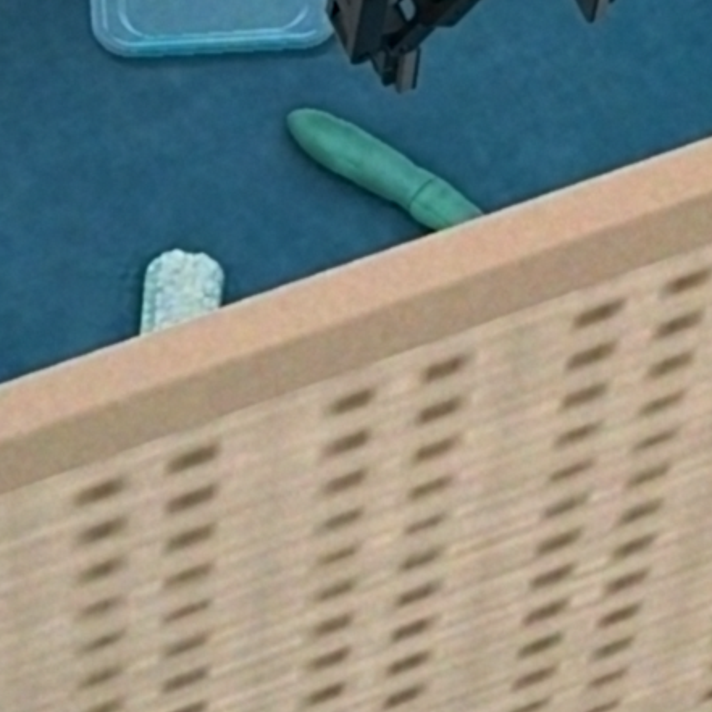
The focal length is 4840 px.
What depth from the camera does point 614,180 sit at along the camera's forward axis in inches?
42.29

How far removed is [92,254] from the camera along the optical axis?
7.187 feet

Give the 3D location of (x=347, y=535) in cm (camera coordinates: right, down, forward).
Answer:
(-0.2, 4.3, 116.7)

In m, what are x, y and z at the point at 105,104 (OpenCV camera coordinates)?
(-0.115, -0.116, 2.231)

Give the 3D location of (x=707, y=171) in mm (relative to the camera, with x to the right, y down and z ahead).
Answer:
(78, -41, 1076)

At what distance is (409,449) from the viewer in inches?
44.95

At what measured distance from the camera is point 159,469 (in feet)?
3.598

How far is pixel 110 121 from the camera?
7.305 ft

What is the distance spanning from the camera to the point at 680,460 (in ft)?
3.974

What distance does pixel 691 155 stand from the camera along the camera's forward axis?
1078 mm

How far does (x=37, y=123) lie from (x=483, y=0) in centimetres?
21.9

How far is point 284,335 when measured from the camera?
1.050m

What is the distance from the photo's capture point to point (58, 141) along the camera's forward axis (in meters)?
2.220
